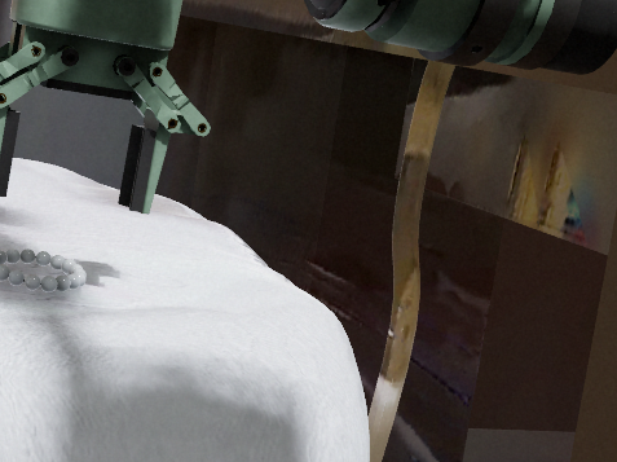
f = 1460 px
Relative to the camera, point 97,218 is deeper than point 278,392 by 301mm.
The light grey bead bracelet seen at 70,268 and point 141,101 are 113mm apart.
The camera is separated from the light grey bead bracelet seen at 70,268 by 905mm.
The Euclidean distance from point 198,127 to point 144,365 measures 160mm.
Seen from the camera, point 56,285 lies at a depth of 867mm.
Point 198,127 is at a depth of 878mm.
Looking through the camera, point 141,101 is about 889mm away.
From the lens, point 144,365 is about 797mm away.
